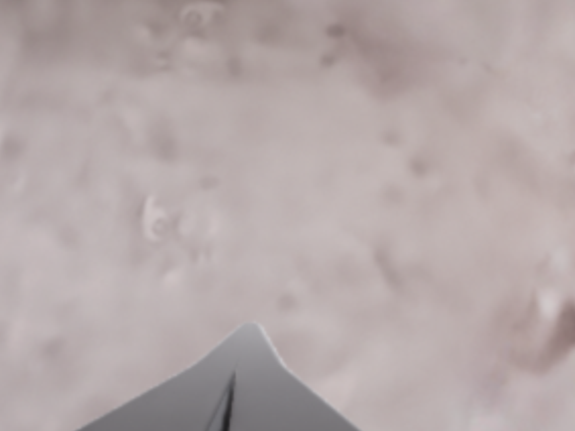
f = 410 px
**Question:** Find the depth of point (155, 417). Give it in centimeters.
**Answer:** 4.3 centimeters

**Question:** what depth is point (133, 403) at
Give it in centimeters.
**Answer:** 4.7 centimeters

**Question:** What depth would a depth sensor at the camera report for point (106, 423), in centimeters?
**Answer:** 4.2 centimeters

